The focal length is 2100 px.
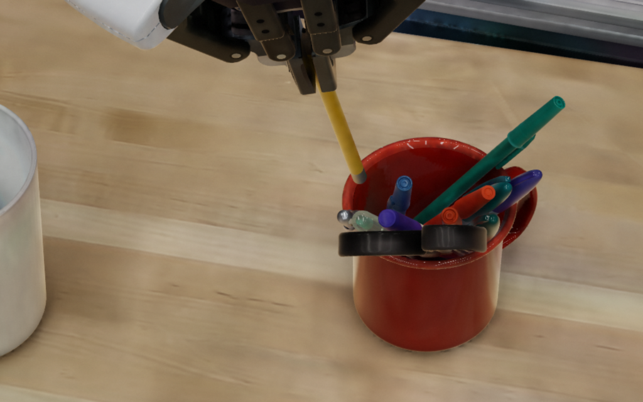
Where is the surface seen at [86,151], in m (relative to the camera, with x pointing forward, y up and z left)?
(1.230, 0.029, 0.137)

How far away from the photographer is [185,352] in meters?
1.131

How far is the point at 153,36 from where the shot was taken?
0.725 meters

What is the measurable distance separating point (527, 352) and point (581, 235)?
0.090 m

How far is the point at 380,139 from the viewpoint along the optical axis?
123.4 cm

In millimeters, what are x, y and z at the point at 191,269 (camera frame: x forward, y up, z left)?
(1169, -38, 73)

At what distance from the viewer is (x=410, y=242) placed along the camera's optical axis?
0.997 m

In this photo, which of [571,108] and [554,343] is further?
[571,108]

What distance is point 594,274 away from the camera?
3.819 ft

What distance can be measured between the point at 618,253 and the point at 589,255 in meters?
0.017

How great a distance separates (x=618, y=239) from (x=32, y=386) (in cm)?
33.6

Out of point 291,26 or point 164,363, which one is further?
point 164,363

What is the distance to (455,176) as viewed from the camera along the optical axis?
113.1 centimetres

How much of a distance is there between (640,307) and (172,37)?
0.393 metres

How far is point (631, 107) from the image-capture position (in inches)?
49.19

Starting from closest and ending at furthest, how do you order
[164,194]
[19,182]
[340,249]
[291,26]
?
1. [291,26]
2. [340,249]
3. [19,182]
4. [164,194]

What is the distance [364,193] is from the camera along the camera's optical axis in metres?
1.117
